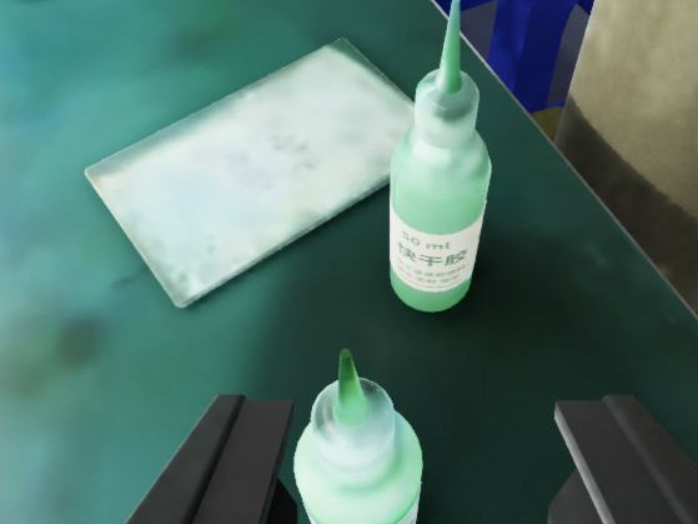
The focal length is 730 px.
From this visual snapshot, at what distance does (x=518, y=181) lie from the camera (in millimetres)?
345

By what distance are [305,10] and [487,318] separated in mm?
216

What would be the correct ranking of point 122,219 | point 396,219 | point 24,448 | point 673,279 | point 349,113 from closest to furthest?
1. point 396,219
2. point 24,448
3. point 122,219
4. point 349,113
5. point 673,279

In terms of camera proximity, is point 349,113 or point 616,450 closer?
point 616,450

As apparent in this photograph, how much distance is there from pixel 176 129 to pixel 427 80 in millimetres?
182

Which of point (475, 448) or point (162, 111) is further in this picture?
point (162, 111)

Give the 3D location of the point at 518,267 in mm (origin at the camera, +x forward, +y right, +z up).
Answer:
(320, 75, -2)

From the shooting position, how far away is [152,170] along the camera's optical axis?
0.353 metres

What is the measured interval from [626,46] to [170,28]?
250mm

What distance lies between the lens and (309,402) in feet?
0.955

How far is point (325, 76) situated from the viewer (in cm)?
38.1

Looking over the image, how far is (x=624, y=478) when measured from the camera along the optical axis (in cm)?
9.0

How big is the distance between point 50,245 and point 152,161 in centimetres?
6.0

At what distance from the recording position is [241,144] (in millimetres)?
359

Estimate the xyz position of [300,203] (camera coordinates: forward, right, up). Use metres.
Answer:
(0.338, -0.022, 0.027)

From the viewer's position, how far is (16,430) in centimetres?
29.1

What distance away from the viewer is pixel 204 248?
0.328m
